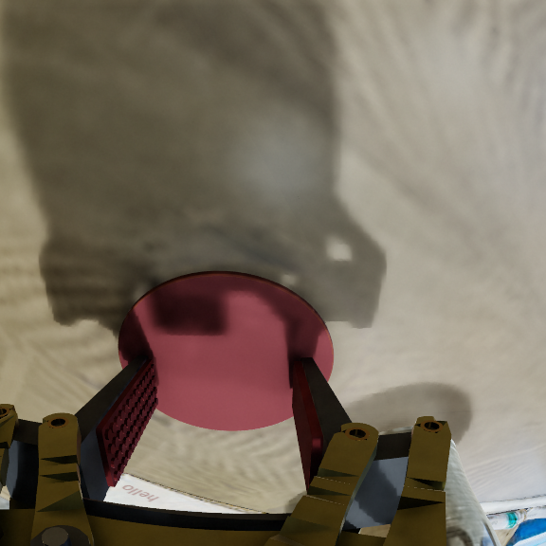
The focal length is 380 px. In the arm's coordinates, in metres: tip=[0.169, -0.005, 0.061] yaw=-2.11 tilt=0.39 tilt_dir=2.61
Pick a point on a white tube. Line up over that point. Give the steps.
White tube: at (507, 518)
Going straight down, the gripper lands at: (224, 377)
Offset right in the image ≈ 0.268 m
Offset up in the image ≈ -0.239 m
Image right, in the arm's axes = (cos(yaw), sin(yaw)) = (cos(-2.11), sin(-2.11)) = (-0.513, -0.858)
Image up, in the arm's axes = (-sin(yaw), cos(yaw)) = (0.858, -0.513)
Move = offset right * image right + offset up * image up = 0.268 * (-0.513, -0.858) + (-0.239) * (0.858, -0.513) = (-0.343, -0.107) m
New position = tip + move = (0.169, -0.005) + (-0.343, -0.107) = (-0.174, -0.112) m
Length of the move = sqrt((-0.343)^2 + (-0.107)^2) = 0.359 m
Lined up before the move (within 0.02 m)? 0.359 >= 0.02, so no
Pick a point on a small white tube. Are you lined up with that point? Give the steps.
Small white tube: at (536, 514)
Going straight down, the gripper lands at: (224, 377)
Offset right in the image ≈ 0.336 m
Offset up in the image ≈ -0.275 m
Image right, in the arm's axes = (cos(yaw), sin(yaw)) = (cos(-2.11), sin(-2.11)) = (-0.513, -0.858)
Image up, in the arm's axes = (-sin(yaw), cos(yaw)) = (0.858, -0.513)
Move = offset right * image right + offset up * image up = 0.336 * (-0.513, -0.858) + (-0.275) * (0.858, -0.513) = (-0.408, -0.147) m
New position = tip + move = (0.169, -0.005) + (-0.408, -0.147) = (-0.239, -0.152) m
Length of the move = sqrt((-0.408)^2 + (-0.147)^2) = 0.434 m
Lined up (within 0.02 m)? 0.434 >= 0.02, so no
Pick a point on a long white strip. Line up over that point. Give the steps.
Long white strip: at (497, 507)
Going straight down, the gripper lands at: (224, 377)
Offset right in the image ≈ 0.241 m
Offset up in the image ≈ -0.211 m
Image right, in the arm's axes = (cos(yaw), sin(yaw)) = (cos(-2.11), sin(-2.11)) = (-0.513, -0.858)
Image up, in the arm's axes = (-sin(yaw), cos(yaw)) = (0.858, -0.513)
Move = offset right * image right + offset up * image up = 0.241 * (-0.513, -0.858) + (-0.211) * (0.858, -0.513) = (-0.305, -0.099) m
New position = tip + move = (0.169, -0.005) + (-0.305, -0.099) = (-0.136, -0.104) m
Length of the move = sqrt((-0.305)^2 + (-0.099)^2) = 0.321 m
Lined up before the move (within 0.02 m)? 0.321 >= 0.02, so no
